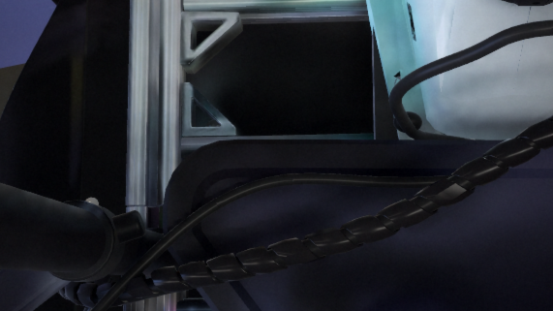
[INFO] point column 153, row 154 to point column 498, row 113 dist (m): 0.240
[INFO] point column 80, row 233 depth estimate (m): 0.324
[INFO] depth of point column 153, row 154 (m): 0.616
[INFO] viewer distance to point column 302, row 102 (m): 0.640
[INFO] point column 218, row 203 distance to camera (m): 0.420
